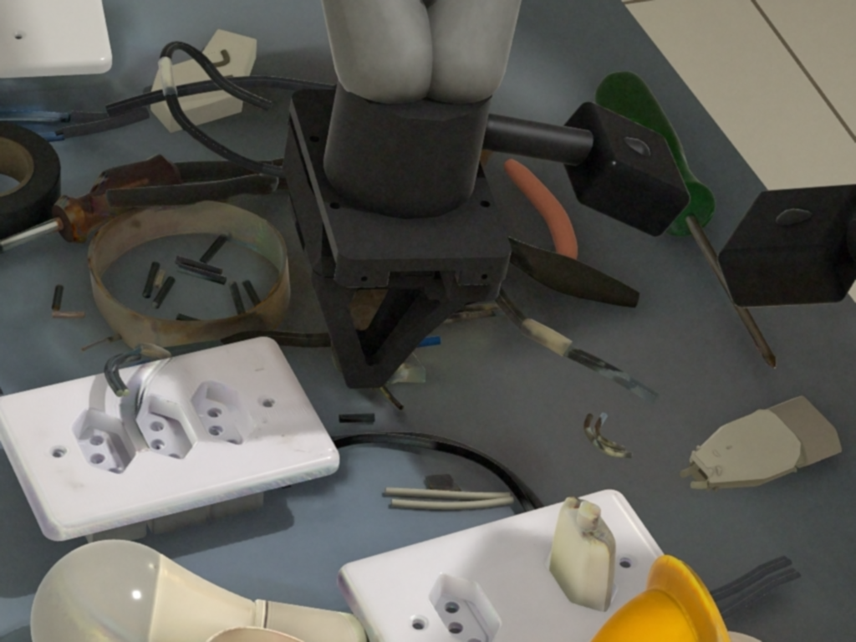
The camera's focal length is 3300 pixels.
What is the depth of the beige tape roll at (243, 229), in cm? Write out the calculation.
Physical size ≈ 8.5 cm
Opposite edges: (91, 284), (287, 260)
Size in the image = sqrt((287 - 91)^2 + (284 - 260)^2) = 197 px
Depth = focal length * physical size / size in the image = 3300 * 8.5 / 197 = 142.4 cm
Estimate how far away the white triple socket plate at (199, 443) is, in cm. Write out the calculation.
Physical size ≈ 11.7 cm
Opposite edges: (18, 479), (315, 411)
Size in the image = sqrt((315 - 18)^2 + (479 - 411)^2) = 305 px
Depth = focal length * physical size / size in the image = 3300 * 11.7 / 305 = 126.6 cm
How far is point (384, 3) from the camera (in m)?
1.17
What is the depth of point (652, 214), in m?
1.24
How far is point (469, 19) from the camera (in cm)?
117.9
